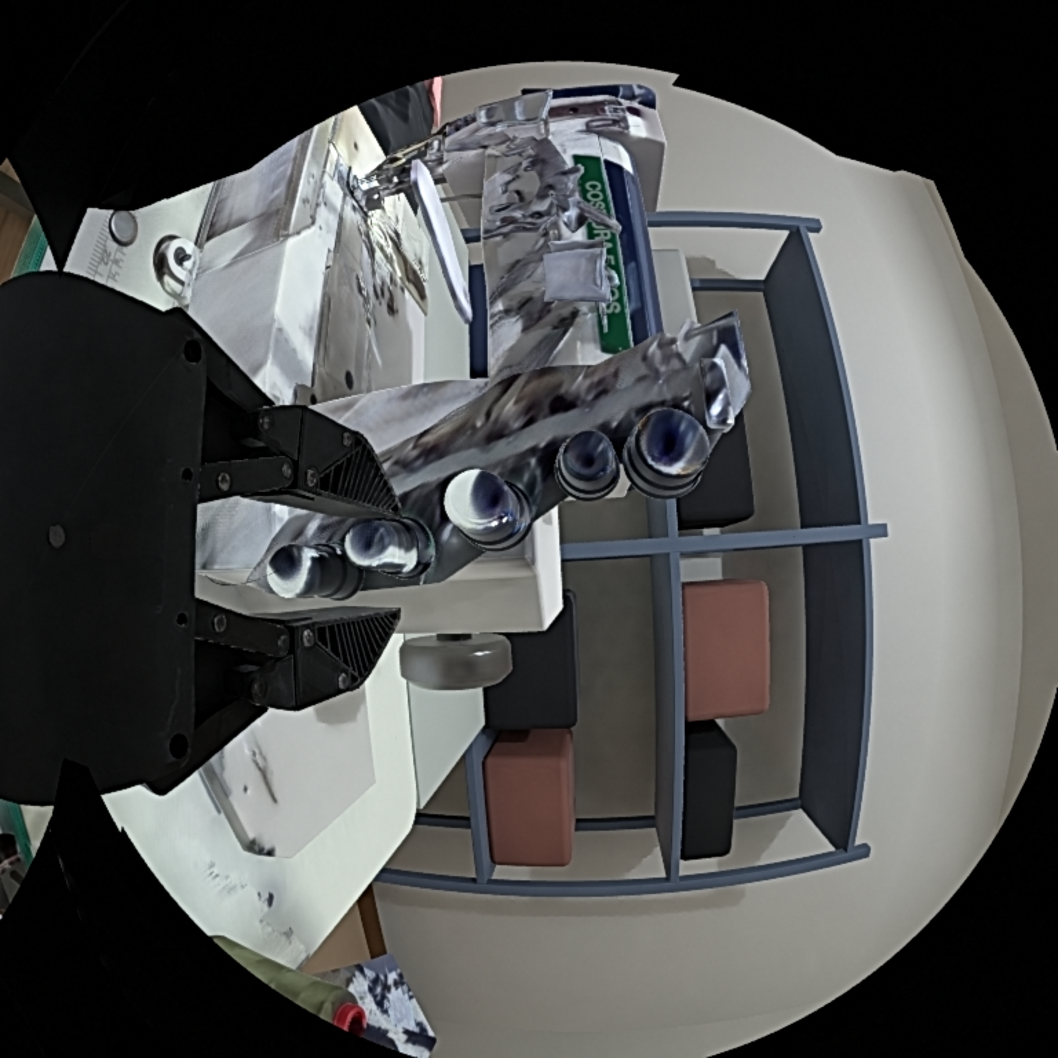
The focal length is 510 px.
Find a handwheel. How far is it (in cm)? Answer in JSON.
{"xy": [422, 666], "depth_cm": 34.9}
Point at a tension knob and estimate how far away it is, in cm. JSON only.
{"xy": [385, 554], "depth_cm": 17.8}
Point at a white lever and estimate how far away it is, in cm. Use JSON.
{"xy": [422, 182], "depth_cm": 17.7}
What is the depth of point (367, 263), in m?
0.36
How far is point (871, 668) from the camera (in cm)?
103.3
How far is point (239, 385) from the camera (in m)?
0.11
